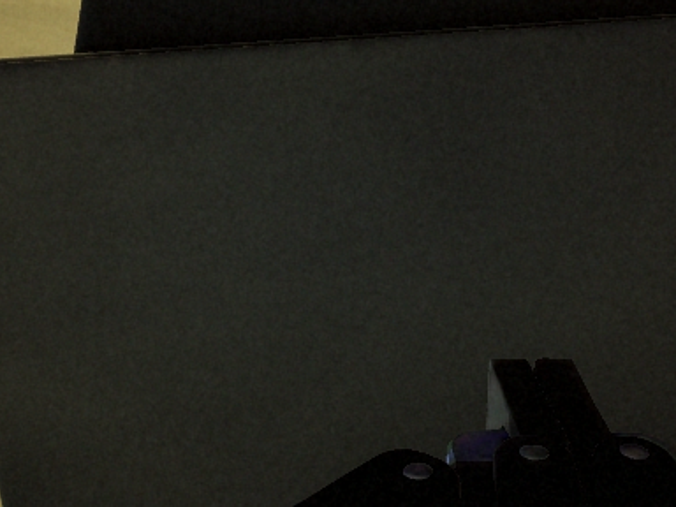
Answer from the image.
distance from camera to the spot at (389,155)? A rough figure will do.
21 centimeters
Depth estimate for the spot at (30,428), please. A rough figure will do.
22 centimeters
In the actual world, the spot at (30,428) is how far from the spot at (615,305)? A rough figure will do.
16 centimeters
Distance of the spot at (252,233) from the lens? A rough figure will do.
21 centimeters
